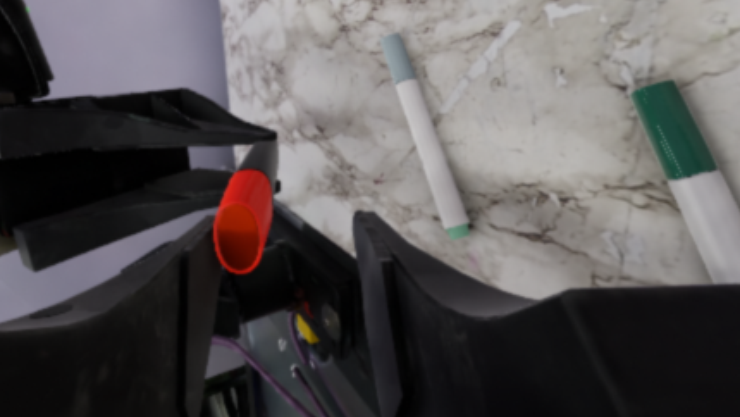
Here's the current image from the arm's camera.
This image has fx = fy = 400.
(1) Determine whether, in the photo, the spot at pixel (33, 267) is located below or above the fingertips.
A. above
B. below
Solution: B.
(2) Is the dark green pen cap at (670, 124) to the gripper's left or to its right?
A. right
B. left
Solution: A.
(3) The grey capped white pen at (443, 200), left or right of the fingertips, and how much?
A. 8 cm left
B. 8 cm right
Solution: B.
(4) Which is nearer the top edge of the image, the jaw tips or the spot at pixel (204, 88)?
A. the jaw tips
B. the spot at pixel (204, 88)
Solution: B.
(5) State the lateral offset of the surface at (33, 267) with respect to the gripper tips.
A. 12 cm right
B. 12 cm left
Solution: B.
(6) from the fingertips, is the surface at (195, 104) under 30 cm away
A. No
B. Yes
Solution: B.
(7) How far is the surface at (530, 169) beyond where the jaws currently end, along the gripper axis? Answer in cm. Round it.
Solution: 3 cm
